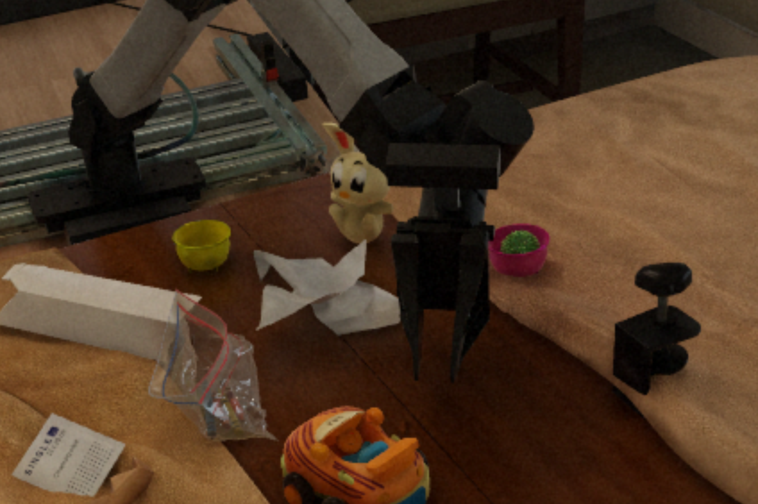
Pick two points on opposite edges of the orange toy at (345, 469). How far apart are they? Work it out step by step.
Real size ≈ 11.2 cm
Edges: (284, 475), (427, 462)
Apparent size = √((427 − 284)² + (475 − 462)²) = 144 px
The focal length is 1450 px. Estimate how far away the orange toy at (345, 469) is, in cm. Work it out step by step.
Depth = focal length × real size / apparent size = 1450 × 11.2 / 144 = 112.8 cm
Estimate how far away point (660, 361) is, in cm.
119.6
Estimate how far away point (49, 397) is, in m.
1.307
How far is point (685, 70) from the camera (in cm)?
175.4
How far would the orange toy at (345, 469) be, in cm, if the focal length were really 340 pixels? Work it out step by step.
Depth = focal length × real size / apparent size = 340 × 11.2 / 144 = 26.4 cm
